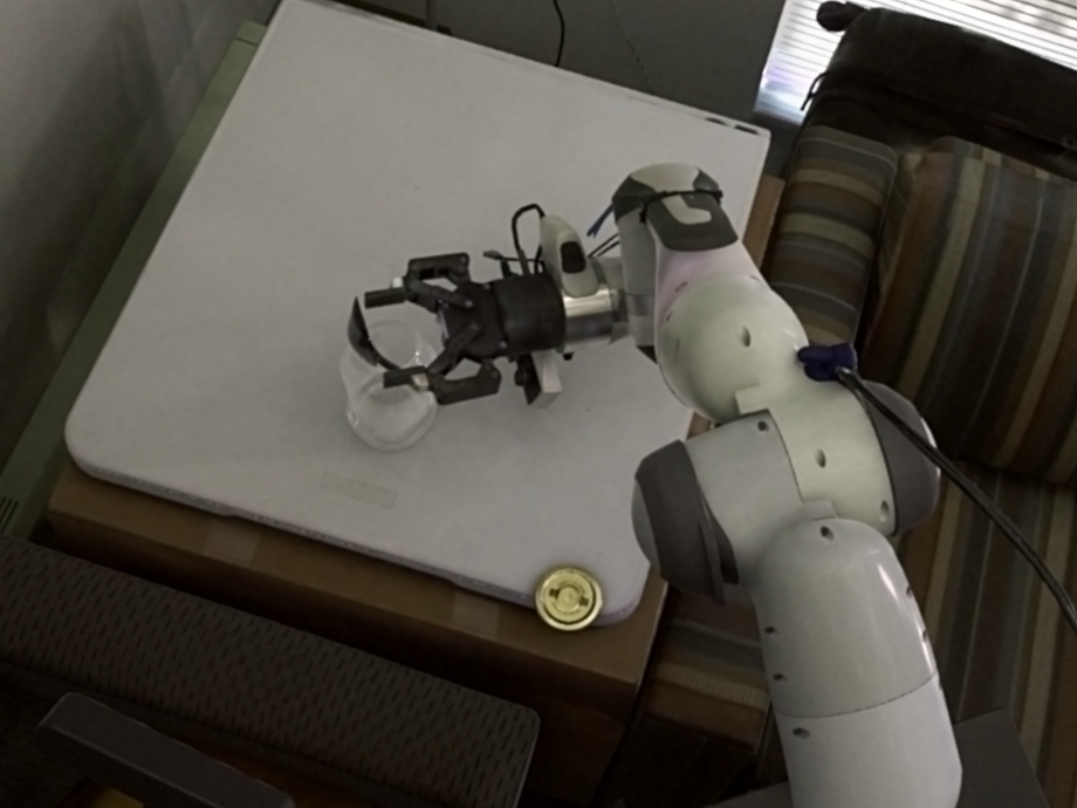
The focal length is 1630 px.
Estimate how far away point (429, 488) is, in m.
1.649
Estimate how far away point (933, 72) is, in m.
2.280
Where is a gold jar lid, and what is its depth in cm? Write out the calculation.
Position in the image: (562, 607)
Edges: (567, 565), (567, 633)
Size in pixels = 633 − 565 = 68 px
Real size ≈ 6.6 cm
Distance from the camera = focal length × real size ÷ size in pixels = 1630 × 6.6 ÷ 68 = 158.2 cm
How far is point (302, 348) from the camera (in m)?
1.704
